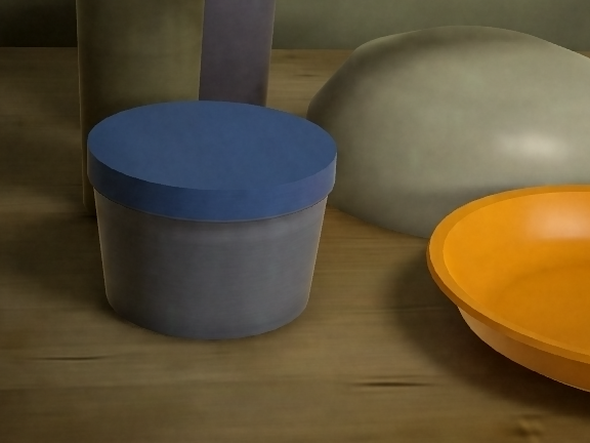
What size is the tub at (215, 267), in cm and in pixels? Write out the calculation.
Physical size ≈ 9.3 cm
Opposite edges: (97, 219), (323, 219)
Size in the image = 323 − 97 = 226 px
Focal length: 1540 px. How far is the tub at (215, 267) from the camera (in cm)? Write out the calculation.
Distance = focal length × physical size ÷ size in the image = 1540 × 9.3 ÷ 226 = 63.4 cm
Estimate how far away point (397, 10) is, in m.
1.034
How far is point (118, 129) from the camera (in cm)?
64.9
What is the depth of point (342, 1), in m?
1.023
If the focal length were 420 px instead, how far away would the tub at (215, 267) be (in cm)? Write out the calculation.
Distance = focal length × physical size ÷ size in the image = 420 × 9.3 ÷ 226 = 17.3 cm
